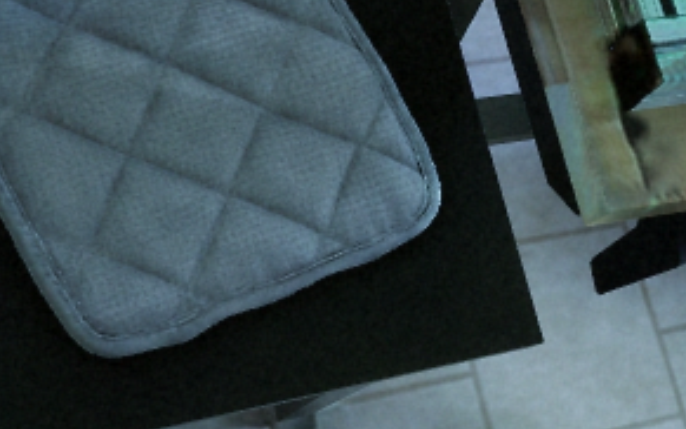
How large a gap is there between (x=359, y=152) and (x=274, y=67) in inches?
2.54

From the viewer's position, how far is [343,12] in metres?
0.46

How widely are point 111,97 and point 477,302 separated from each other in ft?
0.71

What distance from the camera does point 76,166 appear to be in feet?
1.33

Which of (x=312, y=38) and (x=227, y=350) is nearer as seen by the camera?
(x=227, y=350)

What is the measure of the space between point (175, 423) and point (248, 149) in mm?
142

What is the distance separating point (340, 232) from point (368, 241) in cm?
1.5

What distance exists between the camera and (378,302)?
42.5cm

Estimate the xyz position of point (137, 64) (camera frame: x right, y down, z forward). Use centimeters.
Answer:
(-10.6, -7.7, 43.0)

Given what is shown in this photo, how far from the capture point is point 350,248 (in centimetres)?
42.1

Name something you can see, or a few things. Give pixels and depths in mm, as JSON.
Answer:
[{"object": "grey quilted pot holder", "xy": [140, 135], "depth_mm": 419}]

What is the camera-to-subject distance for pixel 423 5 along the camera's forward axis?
48.4 cm

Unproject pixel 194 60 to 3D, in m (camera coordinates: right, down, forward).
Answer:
(-0.078, -0.081, 0.437)

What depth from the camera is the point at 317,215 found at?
1.388 ft

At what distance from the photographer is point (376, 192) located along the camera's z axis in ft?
1.42

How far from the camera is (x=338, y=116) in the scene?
1.447 ft
